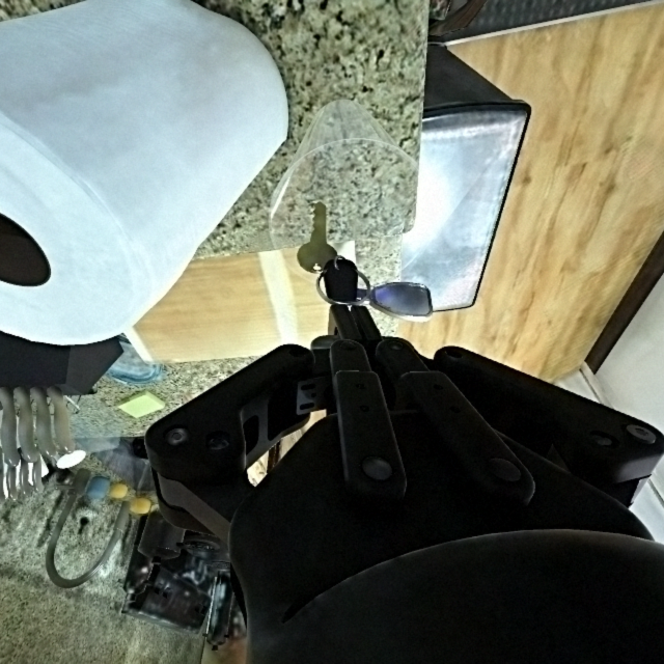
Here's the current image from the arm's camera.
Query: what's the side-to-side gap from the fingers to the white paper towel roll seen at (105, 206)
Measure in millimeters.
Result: left 103 mm
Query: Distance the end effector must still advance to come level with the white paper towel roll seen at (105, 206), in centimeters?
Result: around 0.6 cm
